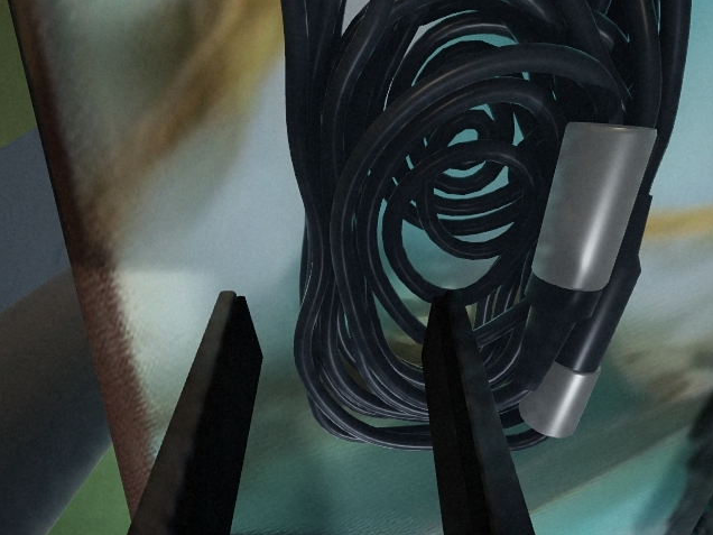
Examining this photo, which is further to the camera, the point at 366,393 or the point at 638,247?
the point at 366,393

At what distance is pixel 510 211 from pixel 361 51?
0.066m

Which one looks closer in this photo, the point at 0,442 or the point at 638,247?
the point at 638,247

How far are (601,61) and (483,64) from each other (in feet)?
0.118

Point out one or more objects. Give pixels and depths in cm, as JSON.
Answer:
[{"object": "coiled black cable", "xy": [570, 305], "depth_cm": 10.0}]

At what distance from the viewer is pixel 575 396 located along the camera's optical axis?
4.77 inches

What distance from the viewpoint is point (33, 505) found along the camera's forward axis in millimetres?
291

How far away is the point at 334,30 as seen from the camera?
0.367 ft

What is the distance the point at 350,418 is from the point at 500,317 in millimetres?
63

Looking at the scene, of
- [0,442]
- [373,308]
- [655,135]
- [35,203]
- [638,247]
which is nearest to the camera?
[655,135]

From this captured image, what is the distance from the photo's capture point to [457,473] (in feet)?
0.255

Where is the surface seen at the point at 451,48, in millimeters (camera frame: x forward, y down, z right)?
(114, -61, 27)

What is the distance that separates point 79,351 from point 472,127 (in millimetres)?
399

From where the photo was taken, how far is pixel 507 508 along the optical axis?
6.9 centimetres

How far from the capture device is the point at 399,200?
0.366ft

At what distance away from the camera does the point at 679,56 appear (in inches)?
3.77

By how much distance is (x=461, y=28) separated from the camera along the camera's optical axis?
0.366 feet

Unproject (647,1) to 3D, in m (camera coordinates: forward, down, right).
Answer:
(0.094, -0.062, 0.068)
